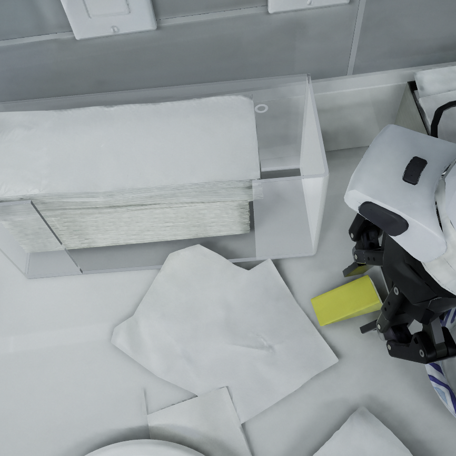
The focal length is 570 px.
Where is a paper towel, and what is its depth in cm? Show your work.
Location: (214, 336)
Opposite edges: (156, 275), (303, 384)
Size in the image = √((303 - 156)² + (384 - 275)²) = 183 px
True size ≈ 17.8 cm
Depth = focal length × true size / size in the image = 570 × 17.8 / 183 = 55.4 cm
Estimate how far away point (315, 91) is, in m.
0.568
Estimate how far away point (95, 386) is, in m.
0.537
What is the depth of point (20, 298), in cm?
58.9
